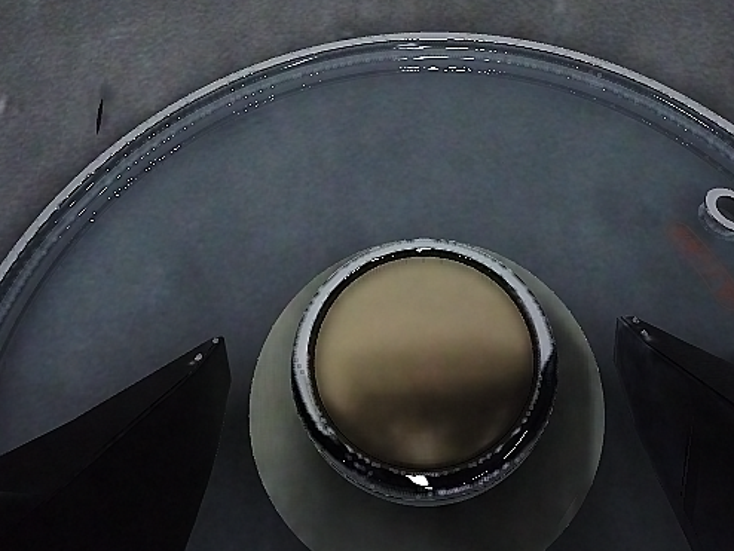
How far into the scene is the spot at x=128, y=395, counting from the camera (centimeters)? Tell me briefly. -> Estimated at 11.0 cm.
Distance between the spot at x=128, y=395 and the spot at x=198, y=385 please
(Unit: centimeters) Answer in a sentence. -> That's roughly 1.2 cm.
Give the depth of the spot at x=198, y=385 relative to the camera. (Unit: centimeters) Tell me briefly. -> Roughly 11.9 cm from the viewpoint.
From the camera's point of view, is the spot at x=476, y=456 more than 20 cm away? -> No.
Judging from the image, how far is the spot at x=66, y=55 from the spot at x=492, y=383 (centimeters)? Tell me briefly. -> Roughly 19.2 cm in a straight line.
